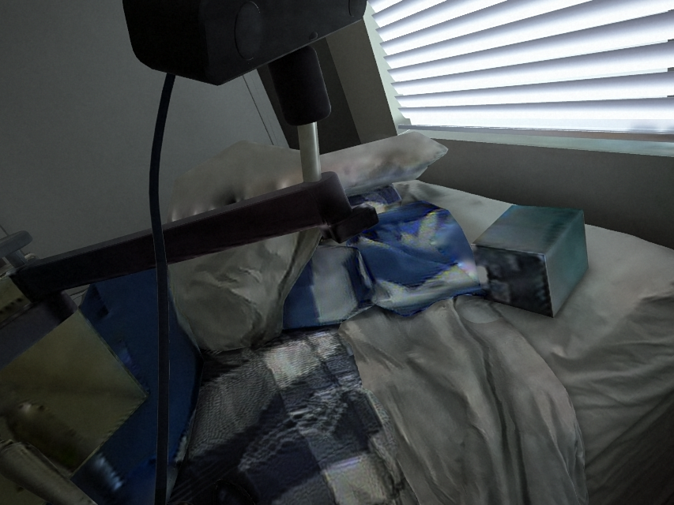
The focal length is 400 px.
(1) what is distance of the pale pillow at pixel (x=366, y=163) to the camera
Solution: 1033 mm
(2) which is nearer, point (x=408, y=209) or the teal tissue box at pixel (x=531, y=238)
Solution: The teal tissue box at pixel (x=531, y=238)
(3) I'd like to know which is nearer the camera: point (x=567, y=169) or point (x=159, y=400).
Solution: Point (x=159, y=400)
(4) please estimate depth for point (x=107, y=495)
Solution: 525 mm
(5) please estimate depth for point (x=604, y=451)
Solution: 466 mm
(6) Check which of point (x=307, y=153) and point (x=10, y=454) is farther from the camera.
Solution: Point (x=10, y=454)
